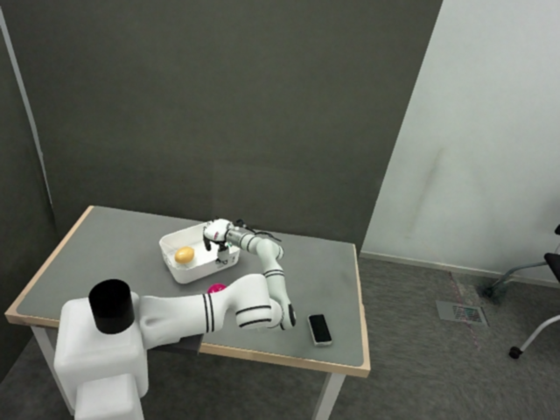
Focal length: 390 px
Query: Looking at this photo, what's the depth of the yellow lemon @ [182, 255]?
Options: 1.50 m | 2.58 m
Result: 1.50 m
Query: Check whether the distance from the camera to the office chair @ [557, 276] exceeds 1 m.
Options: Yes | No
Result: Yes
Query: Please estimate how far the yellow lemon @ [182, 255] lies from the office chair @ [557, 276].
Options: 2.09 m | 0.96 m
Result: 2.09 m
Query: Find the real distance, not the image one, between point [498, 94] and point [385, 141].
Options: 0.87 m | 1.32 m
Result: 0.87 m
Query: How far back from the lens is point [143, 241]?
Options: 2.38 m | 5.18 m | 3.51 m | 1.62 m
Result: 1.62 m
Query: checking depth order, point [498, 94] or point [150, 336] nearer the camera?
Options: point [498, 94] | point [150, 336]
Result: point [150, 336]
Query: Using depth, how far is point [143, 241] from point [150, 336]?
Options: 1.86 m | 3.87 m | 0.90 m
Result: 0.90 m
